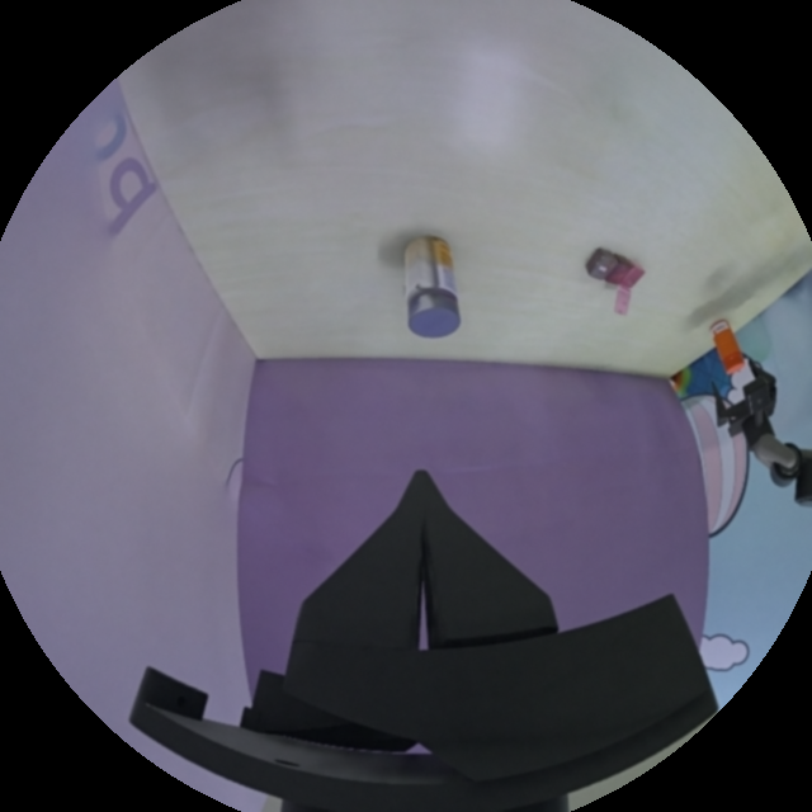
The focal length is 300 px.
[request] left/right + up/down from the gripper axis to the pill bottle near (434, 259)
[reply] 19 millimetres to the right, 78 millimetres up.
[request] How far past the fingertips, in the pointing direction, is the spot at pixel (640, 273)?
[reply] ~269 millimetres.
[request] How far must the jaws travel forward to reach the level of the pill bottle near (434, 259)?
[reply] ~235 millimetres.
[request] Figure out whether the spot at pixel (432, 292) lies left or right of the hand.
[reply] Right.
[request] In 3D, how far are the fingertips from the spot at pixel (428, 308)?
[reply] ~193 millimetres.
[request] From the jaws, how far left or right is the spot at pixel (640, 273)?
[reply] 310 millimetres to the right.
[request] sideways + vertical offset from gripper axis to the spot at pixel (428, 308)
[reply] 11 millimetres to the right, 32 millimetres up.
